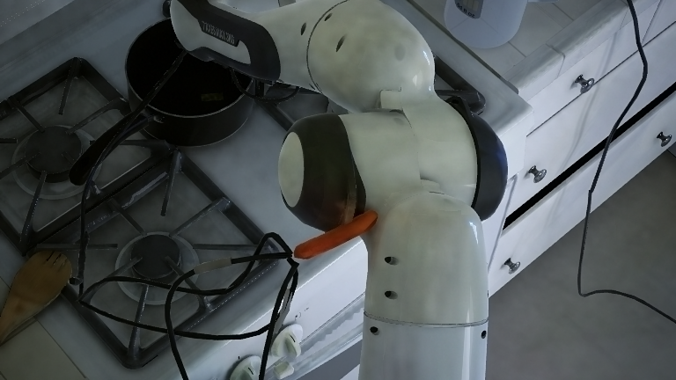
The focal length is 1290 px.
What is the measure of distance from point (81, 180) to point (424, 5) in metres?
0.64

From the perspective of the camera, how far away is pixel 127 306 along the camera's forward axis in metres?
1.74

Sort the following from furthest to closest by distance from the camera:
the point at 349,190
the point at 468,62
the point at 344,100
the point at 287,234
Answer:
the point at 468,62 → the point at 287,234 → the point at 344,100 → the point at 349,190

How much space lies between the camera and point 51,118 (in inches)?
74.84

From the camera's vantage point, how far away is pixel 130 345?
1.65 meters

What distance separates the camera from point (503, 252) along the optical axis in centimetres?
249.0

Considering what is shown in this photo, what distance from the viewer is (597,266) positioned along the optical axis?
285.2 cm

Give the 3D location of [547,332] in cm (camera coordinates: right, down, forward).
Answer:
(44.6, 30.5, 275.5)

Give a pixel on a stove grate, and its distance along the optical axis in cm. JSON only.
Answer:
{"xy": [64, 69], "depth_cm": 190.4}

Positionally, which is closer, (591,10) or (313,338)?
(313,338)

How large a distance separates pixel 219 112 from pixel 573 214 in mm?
1127

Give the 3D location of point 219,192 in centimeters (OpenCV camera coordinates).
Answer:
(-16.5, 0.3, 180.3)

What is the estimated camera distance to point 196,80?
1.91 m

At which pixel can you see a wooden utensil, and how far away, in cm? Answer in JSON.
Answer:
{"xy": [21, 306], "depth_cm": 167.7}

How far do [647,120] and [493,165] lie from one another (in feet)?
4.83

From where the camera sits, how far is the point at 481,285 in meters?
1.11

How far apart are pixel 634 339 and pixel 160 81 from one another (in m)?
1.52

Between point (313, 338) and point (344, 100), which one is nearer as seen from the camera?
point (344, 100)

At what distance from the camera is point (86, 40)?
1947 mm

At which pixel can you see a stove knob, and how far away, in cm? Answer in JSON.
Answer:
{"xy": [290, 344], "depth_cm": 174.8}
